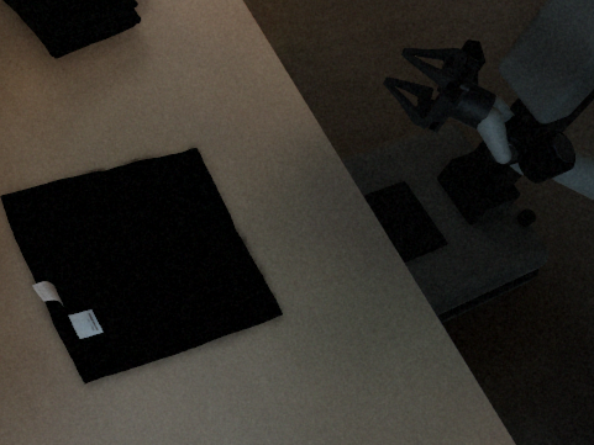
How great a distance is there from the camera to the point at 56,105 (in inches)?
51.97

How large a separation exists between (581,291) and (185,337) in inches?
62.72

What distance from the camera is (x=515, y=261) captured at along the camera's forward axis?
2.180m

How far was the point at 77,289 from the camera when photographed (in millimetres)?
1163

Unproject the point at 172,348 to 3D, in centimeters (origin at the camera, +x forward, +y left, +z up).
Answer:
(116.1, 17.2, -17.3)

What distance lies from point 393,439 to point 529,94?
33.77 inches

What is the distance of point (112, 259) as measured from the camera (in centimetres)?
120.5

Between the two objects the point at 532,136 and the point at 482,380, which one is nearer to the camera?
the point at 532,136

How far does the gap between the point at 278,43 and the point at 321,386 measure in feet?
5.247

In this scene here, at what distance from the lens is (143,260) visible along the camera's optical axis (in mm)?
1220

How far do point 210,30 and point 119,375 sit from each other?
673mm

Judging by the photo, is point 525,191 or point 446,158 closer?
point 446,158

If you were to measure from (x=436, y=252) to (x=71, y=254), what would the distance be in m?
1.138

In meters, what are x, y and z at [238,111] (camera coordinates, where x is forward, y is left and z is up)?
(1.430, 0.098, 0.186)

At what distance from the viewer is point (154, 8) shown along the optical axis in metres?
1.495

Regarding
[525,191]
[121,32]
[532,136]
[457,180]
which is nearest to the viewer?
[121,32]

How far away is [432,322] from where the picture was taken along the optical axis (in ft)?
4.355

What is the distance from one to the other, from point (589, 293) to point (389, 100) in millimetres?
803

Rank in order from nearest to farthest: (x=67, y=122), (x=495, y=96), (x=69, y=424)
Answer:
(x=69, y=424), (x=495, y=96), (x=67, y=122)

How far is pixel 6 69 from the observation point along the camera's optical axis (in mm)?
1326

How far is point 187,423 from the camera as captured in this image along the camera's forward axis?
3.663 ft

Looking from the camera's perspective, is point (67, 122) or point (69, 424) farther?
point (67, 122)

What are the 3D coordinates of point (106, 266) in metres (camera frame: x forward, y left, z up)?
(1.195, 0.270, -0.063)
